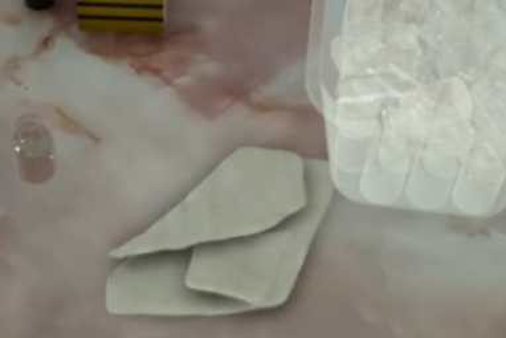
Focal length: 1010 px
What does the small clear bottle @ [40, 149] measure across? Answer in a sentence.
Answer:
The small clear bottle @ [40, 149] has a width of 2 cm.
The small clear bottle @ [40, 149] is how far from the cream cloth @ [265, 239]? Answer in a sentence.
Answer:
Measured point to point, the cream cloth @ [265, 239] and the small clear bottle @ [40, 149] are 11 cm apart.
